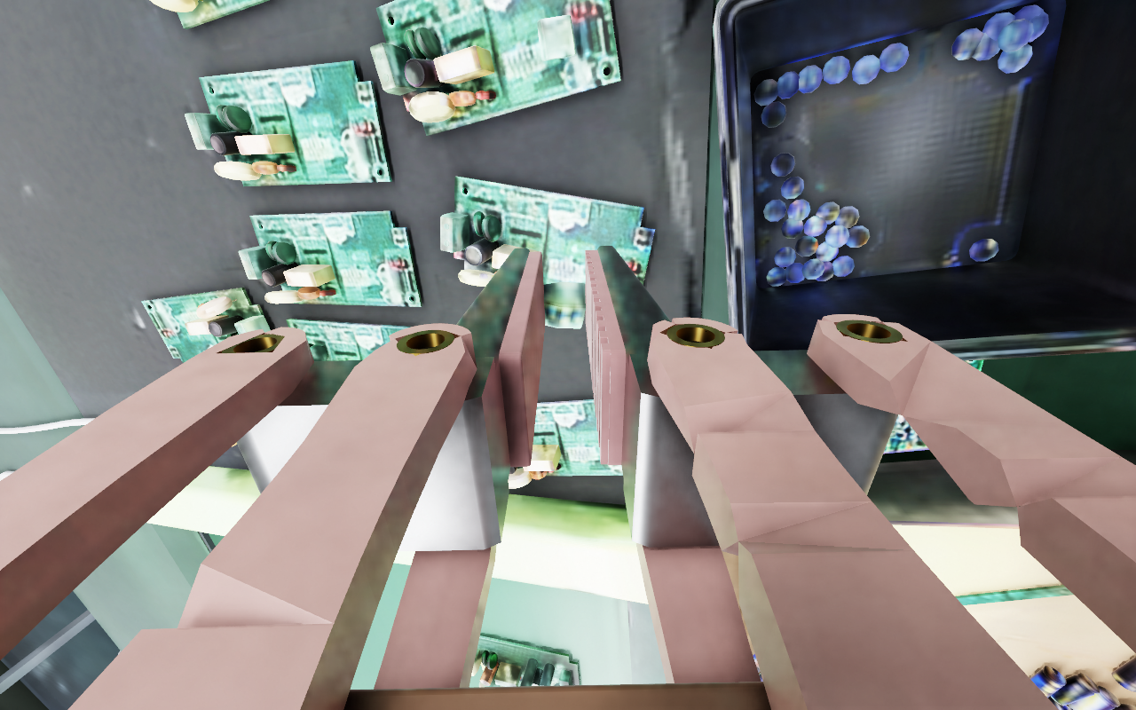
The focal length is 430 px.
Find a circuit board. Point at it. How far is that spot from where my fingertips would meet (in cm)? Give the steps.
Where the fingertips would meet: pixel (564, 289), depth ≈ 10.9 cm
Circuit board: pixel (360, 275), depth ≈ 21.6 cm
Forward = object depth - fingertip depth = 21.6 - 10.9 = 10.7 cm
Right of the fingertips ≈ -10.3 cm
Down from the fingertips ≈ -2.3 cm
Total distance = sqrt(forward^2 + right^2 + down^2) = sqrt(10.7^2 + (-10.3)^2 + (-2.3)^2) = 15.0 cm
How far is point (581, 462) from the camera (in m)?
0.231
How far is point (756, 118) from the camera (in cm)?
15.3
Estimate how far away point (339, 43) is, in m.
0.176
